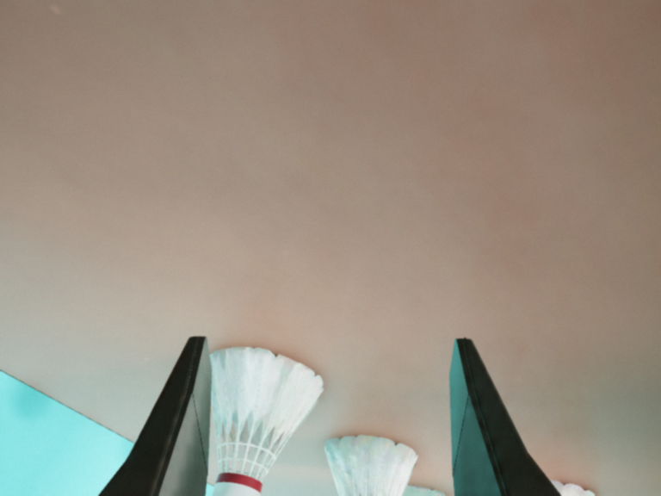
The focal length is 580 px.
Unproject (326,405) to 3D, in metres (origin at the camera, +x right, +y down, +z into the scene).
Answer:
(-0.002, 0.086, 0.319)

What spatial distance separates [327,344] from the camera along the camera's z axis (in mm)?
265

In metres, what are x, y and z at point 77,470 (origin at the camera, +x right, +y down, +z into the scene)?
(-0.169, 0.149, 0.387)

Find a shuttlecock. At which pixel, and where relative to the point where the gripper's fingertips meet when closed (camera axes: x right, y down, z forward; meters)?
(244, 392), offset (-0.041, 0.040, 0.154)

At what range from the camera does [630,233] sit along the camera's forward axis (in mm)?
180

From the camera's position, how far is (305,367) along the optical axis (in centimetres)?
28.6

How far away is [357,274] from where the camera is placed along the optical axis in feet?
0.721

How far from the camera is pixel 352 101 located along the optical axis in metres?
0.158

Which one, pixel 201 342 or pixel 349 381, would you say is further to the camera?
pixel 349 381

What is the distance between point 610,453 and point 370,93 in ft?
0.838

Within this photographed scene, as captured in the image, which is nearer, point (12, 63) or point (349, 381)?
point (12, 63)

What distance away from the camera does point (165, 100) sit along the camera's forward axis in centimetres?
16.8

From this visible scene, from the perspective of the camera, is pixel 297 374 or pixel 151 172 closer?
pixel 151 172

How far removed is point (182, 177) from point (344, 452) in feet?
0.723

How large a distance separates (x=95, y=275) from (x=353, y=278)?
4.50 inches

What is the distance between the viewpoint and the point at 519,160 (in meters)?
0.165

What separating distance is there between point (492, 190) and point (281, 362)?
14.7 cm

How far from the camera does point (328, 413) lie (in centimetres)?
32.8
